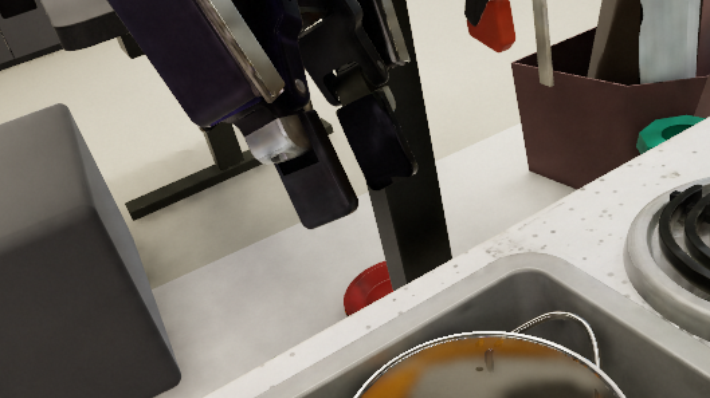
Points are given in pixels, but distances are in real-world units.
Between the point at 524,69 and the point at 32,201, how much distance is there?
0.93m

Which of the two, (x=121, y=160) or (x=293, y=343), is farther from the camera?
(x=121, y=160)

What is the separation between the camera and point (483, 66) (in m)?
2.05

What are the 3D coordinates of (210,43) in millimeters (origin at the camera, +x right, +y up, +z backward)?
(-41, 44, -190)

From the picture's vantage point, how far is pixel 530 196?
4.635 ft

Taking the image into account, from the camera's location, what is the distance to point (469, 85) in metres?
1.96

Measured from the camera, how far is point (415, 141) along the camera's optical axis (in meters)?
0.76

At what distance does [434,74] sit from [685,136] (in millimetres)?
1689

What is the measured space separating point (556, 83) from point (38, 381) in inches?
41.38

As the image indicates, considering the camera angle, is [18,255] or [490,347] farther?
[18,255]

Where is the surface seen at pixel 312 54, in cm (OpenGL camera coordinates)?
(-1.7, 5.8, -26.7)

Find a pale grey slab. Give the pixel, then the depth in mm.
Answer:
(666, 2), 1074 mm

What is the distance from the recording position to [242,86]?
193 mm

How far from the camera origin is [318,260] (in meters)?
1.39

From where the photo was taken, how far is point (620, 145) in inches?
48.57

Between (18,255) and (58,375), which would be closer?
(18,255)

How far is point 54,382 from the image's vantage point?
104.1 centimetres

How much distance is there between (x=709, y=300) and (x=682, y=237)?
0.158 feet
